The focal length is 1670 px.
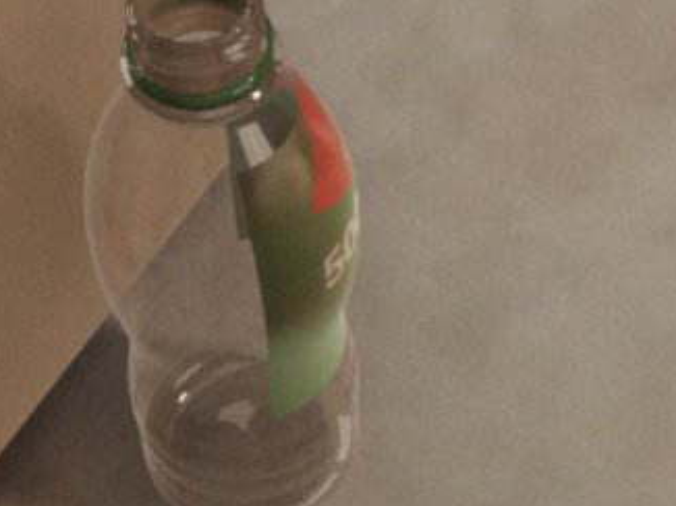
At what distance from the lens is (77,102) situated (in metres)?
0.42

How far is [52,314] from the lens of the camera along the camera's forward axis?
461mm

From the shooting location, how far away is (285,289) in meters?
0.36

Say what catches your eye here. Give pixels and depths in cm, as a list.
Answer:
- clear plastic bottle (235, 198): 34.4 cm

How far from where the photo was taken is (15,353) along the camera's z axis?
45.1 cm

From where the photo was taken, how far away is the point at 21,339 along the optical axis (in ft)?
1.48

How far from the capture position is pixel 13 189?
41.3 cm

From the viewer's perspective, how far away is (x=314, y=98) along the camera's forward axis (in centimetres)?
36.0
